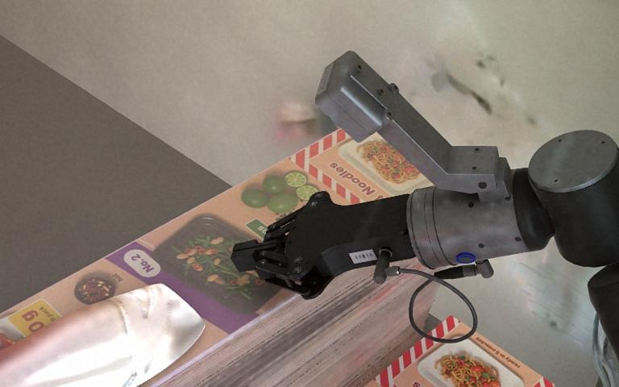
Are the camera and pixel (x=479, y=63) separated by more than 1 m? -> yes
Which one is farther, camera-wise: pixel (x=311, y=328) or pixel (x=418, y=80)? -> pixel (x=418, y=80)
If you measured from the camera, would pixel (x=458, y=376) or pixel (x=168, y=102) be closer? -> pixel (x=458, y=376)
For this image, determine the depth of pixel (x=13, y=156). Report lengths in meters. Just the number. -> 1.36
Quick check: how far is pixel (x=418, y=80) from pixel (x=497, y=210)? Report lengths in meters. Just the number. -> 1.09
